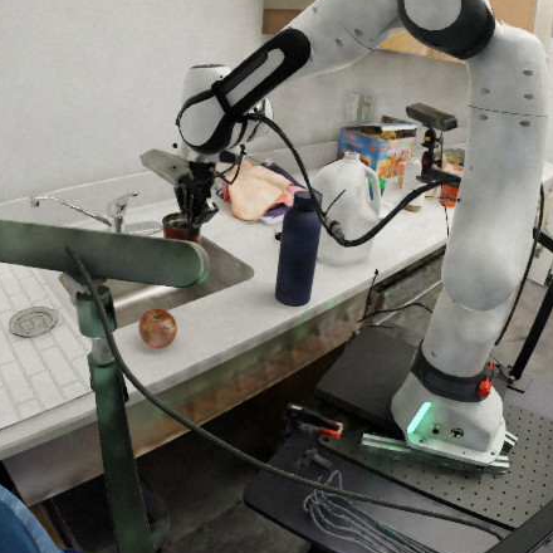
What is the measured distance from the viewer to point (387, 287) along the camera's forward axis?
43.01 inches

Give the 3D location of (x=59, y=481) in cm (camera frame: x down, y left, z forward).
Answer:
(35.2, 35.8, 63.6)

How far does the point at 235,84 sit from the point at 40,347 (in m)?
0.52

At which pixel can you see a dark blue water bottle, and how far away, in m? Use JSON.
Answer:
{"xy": [290, 280], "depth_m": 0.838}

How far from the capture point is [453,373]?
2.087 feet

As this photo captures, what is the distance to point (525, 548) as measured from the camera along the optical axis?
22.6cm

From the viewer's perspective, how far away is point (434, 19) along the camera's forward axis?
1.358 feet

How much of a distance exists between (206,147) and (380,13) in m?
0.32

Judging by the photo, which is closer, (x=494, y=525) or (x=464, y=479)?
(x=494, y=525)

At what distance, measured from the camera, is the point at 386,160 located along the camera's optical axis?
1628 millimetres

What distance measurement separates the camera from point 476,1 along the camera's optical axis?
1.289 feet

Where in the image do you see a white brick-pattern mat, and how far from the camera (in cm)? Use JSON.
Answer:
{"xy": [53, 371], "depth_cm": 62.8}

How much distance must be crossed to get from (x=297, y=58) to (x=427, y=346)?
18.31 inches

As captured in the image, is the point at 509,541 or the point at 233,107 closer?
the point at 509,541

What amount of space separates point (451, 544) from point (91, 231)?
0.66m

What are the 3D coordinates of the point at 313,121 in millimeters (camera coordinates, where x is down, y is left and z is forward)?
(-567, -140, 1566)

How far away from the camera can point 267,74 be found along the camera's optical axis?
1.873ft

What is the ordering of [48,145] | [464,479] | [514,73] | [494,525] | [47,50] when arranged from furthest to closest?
1. [48,145]
2. [47,50]
3. [464,479]
4. [494,525]
5. [514,73]

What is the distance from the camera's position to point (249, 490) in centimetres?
64.4
